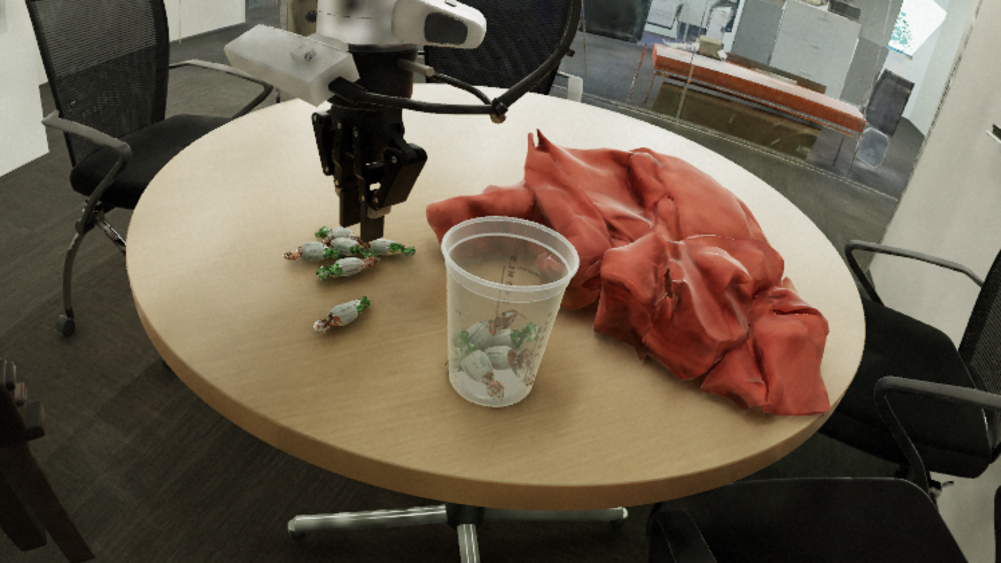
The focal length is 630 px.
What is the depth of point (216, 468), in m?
1.208
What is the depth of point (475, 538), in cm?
112.5
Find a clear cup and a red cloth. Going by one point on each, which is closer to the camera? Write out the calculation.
Clear cup: at (497, 278), depth ≈ 47.1 cm
Red cloth: at (633, 204), depth ≈ 65.2 cm
Compare the depths: 47.1 < 65.2
Closer to the camera: clear cup
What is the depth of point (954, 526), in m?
1.185
